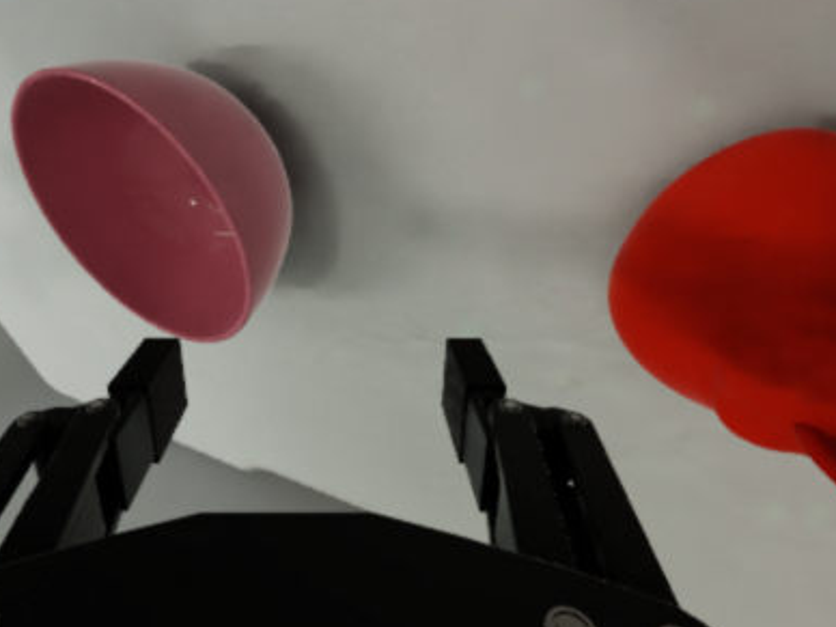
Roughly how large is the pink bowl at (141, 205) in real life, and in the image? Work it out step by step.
Actual size ≈ 12.7 cm
Opposite edges: (45, 69), (269, 292)
Apparent size = √((269 − 45)² + (292 − 69)²) = 316 px
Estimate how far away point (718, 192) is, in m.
0.138
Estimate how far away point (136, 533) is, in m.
0.062
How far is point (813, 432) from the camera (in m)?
0.113
